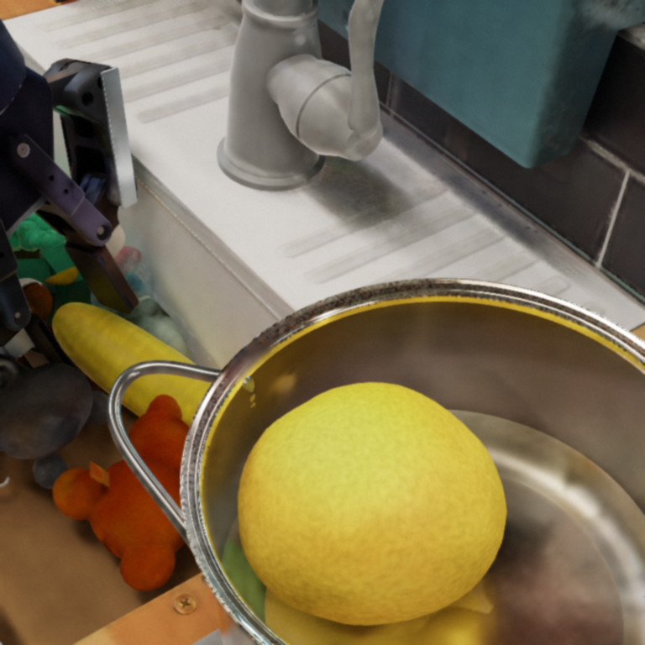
The image puts point (539, 414) at a depth of 13.3 inches.
From where the picture was taken, the yellow ball at (390, 485) is about 11.0 inches away.
Judging by eye, point (17, 291) is 18.3 inches from the camera.
The distance from the camera to point (135, 411) is 20.2 inches.
Judging by eye, point (427, 96) is 18.3 inches from the camera.
Of point (345, 526) and point (148, 550), the one farther from the camera is point (148, 550).
Point (100, 87) lies at roughly 18.7 inches from the camera.
